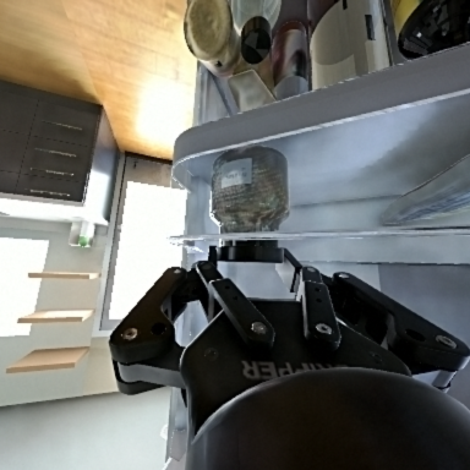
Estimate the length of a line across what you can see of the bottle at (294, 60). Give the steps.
Actual size ≈ 5.2 cm
Edges: (271, 61), (307, 60)
Size in the image = √((307 − 271)² + (61 − 60)²) = 36 px
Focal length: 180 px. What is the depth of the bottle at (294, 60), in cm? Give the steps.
Depth = focal length × actual size ÷ size in the image = 180 × 5.2 ÷ 36 = 26.0 cm
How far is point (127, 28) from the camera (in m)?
1.023
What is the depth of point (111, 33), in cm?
104.8
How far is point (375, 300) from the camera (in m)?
0.095
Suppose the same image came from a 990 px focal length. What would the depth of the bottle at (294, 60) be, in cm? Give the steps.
Depth = focal length × actual size ÷ size in the image = 990 × 5.2 ÷ 36 = 143.0 cm
